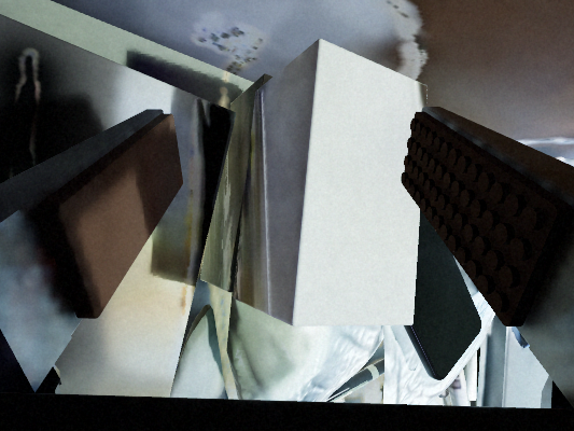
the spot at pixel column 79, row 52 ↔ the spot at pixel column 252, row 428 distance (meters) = 0.20
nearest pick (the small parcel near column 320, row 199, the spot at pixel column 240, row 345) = small parcel near column 320, row 199
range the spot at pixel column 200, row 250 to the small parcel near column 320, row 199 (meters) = 0.09
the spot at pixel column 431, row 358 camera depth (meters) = 0.25
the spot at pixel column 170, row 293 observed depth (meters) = 0.19
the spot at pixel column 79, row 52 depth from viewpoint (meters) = 0.17
